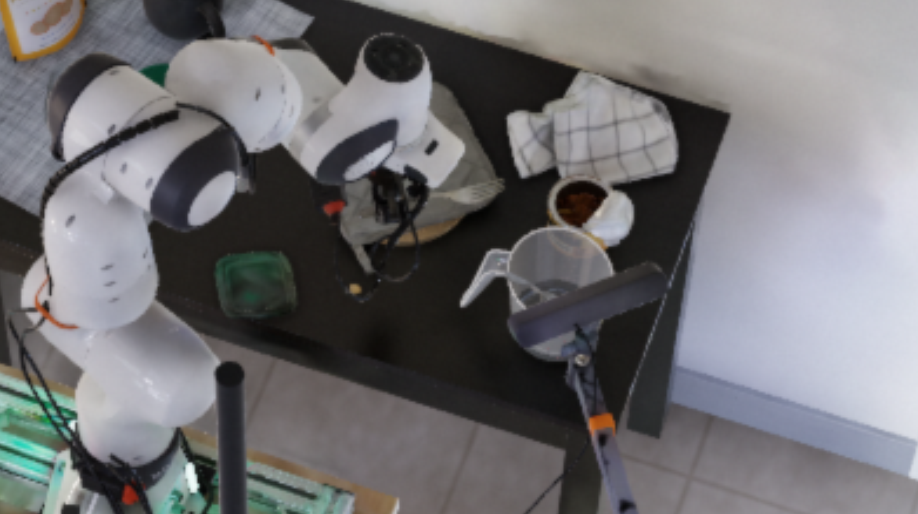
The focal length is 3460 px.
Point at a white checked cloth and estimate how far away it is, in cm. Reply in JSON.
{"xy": [628, 139], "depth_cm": 430.5}
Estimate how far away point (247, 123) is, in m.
3.568
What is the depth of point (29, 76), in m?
4.418
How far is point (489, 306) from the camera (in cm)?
422.6
